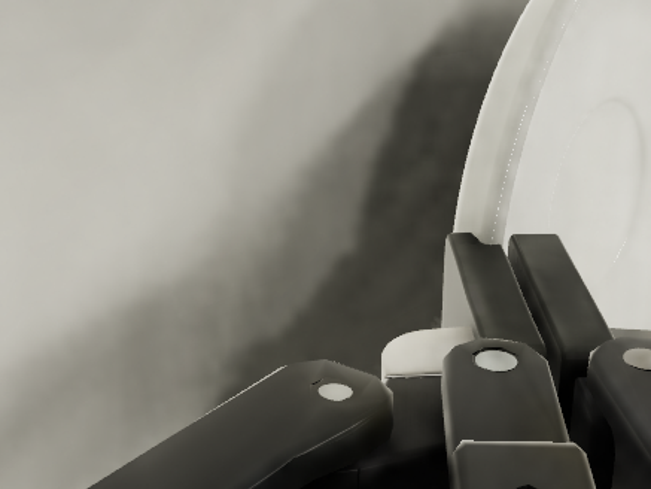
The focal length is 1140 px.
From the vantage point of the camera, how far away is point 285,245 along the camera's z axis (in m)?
0.184

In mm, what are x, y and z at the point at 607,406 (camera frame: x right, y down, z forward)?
(30, 17, 122)

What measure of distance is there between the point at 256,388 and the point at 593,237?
0.116m

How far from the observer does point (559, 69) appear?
0.191 meters

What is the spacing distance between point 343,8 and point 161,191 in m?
0.043

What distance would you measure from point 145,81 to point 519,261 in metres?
0.057

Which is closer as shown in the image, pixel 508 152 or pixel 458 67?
pixel 508 152

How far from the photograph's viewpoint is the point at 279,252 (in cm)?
18.3

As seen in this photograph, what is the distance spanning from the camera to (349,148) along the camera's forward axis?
189 millimetres

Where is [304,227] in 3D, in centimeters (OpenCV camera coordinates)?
(-0.3, -0.3, 18.6)

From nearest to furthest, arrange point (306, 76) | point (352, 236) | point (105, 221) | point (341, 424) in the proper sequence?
point (341, 424) → point (105, 221) → point (306, 76) → point (352, 236)

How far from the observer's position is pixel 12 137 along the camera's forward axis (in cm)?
13.8

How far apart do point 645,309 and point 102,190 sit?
136 mm

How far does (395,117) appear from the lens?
197mm

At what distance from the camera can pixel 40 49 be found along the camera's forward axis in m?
0.137

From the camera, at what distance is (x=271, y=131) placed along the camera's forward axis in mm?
173

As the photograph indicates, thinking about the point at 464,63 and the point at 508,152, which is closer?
the point at 508,152

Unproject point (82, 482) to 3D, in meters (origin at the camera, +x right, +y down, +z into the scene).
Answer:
(-0.034, 0.033, 0.164)

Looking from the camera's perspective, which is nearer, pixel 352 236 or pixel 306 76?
pixel 306 76

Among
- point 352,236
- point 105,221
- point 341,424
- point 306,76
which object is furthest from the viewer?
point 352,236

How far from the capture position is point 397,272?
0.211m

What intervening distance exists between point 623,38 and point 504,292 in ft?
0.266

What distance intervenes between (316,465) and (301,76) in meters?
0.078
